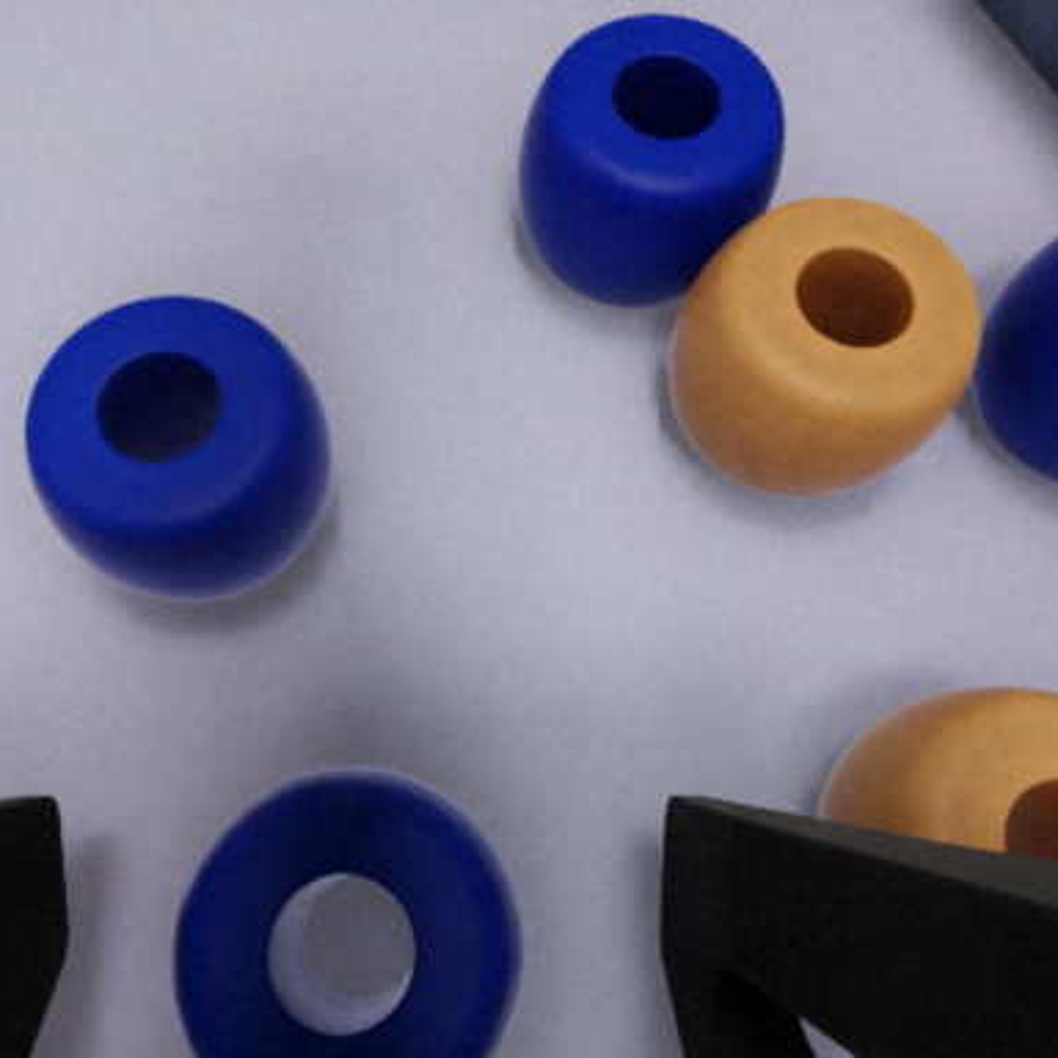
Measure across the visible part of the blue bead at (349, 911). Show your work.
Real size ~ 2.6 cm
Edge pixels: (179, 911), (520, 911)
Size in the image = 520 - 179 = 341 px
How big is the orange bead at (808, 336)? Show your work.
Real size ~ 2.7 cm
Edge pixels: (720, 248), (919, 447)
Size in the image = sqrt((919 - 720)**2 + (447 - 248)**2) = 281 px
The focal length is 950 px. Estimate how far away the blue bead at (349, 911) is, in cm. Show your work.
Depth = focal length * real size / size in the image = 950 * 2.6 / 341 = 7.2 cm
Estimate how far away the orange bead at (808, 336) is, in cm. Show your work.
Depth = focal length * real size / size in the image = 950 * 2.7 / 281 = 9.1 cm
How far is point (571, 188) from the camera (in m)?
0.097
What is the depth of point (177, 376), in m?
0.091
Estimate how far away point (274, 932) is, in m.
0.072
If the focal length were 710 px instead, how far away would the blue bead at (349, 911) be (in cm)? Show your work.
Depth = focal length * real size / size in the image = 710 * 2.6 / 341 = 5.4 cm
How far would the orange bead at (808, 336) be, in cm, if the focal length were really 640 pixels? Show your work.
Depth = focal length * real size / size in the image = 640 * 2.7 / 281 = 6.1 cm
